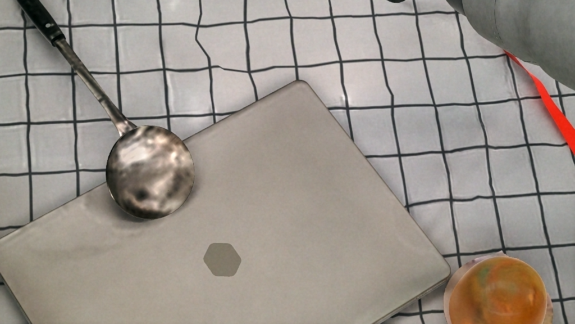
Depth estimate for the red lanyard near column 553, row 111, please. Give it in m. 1.150 meters
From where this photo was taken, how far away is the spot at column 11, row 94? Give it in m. 1.118 meters
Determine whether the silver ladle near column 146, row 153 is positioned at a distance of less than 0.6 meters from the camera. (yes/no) No
